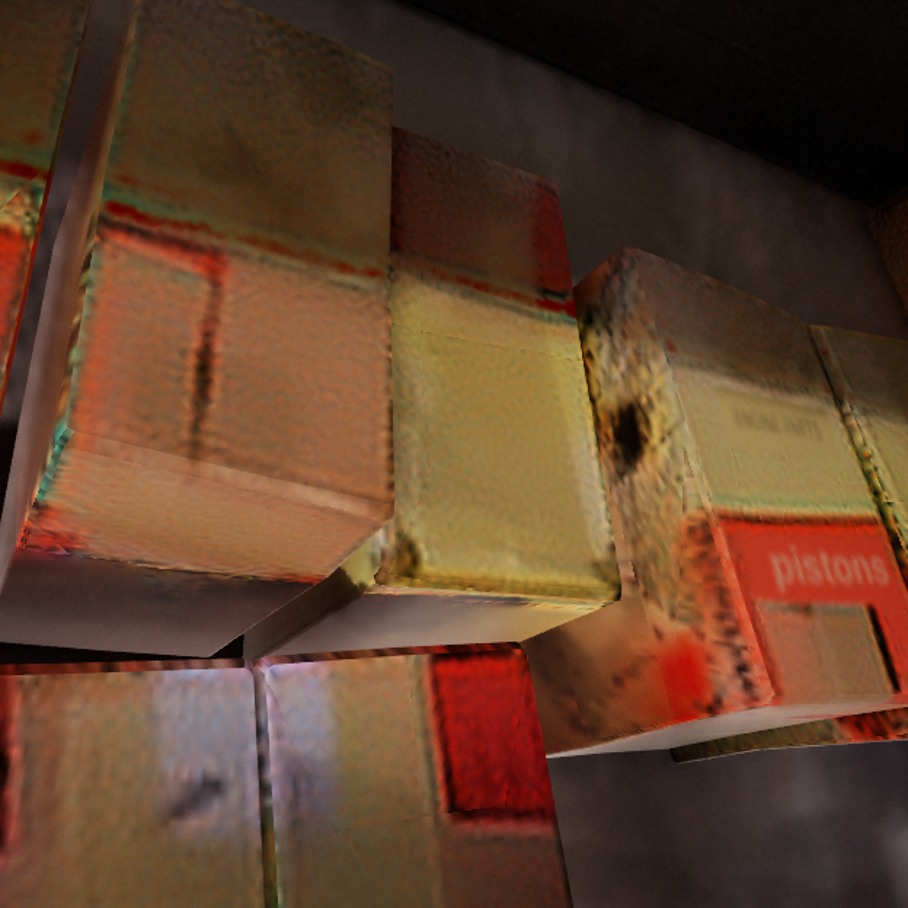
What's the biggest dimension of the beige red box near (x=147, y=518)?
14.9 cm.
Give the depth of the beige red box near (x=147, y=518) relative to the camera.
15.7 cm.
